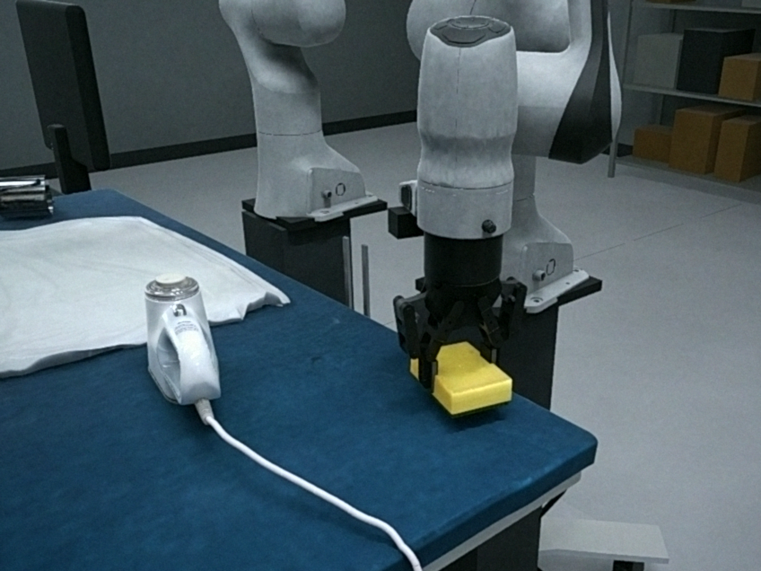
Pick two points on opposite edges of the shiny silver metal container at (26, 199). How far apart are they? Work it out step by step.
True size ≈ 6.6 cm
Endpoints: (25, 176), (27, 216)
Apparent size = √((27 - 25)² + (216 - 176)²) = 40 px
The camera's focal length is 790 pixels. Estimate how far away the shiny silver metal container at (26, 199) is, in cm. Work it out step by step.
Distance from the camera = focal length · true size / apparent size = 790 · 6.6 / 40 = 130.3 cm
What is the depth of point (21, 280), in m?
1.082
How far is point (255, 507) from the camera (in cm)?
66.5
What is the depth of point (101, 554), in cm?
61.0
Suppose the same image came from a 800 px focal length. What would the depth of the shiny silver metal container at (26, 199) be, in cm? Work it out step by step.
Distance from the camera = focal length · true size / apparent size = 800 · 6.6 / 40 = 132.0 cm
